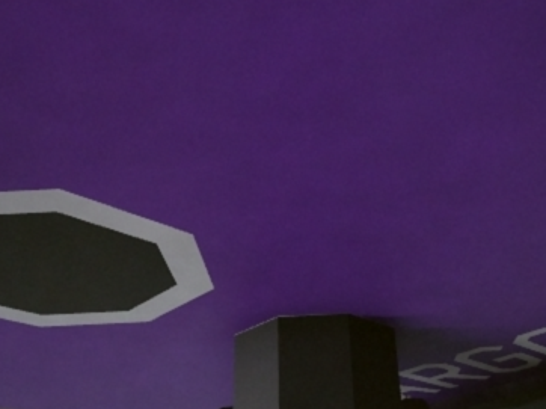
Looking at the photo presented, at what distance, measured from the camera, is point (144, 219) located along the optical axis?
68mm

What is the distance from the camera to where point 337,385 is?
8.7 centimetres

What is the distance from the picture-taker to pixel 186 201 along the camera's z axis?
0.214 feet

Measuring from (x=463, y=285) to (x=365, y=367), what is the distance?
1.7cm

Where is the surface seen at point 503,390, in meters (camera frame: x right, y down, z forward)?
(0.040, 0.032, 0.122)

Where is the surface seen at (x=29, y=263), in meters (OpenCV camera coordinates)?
(-0.026, 0.006, 0.077)

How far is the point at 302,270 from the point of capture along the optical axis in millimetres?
79

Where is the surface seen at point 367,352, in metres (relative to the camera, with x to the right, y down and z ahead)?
(0.012, 0.019, 0.091)

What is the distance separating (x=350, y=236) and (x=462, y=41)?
0.097 feet

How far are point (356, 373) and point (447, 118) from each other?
4.4cm

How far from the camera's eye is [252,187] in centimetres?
6.3

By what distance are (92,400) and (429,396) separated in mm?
61

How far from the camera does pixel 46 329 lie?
0.311 feet

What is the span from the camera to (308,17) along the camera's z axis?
44 millimetres

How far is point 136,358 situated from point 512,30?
79mm

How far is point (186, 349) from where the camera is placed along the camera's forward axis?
0.103m

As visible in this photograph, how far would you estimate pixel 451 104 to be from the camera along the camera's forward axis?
5.2 cm
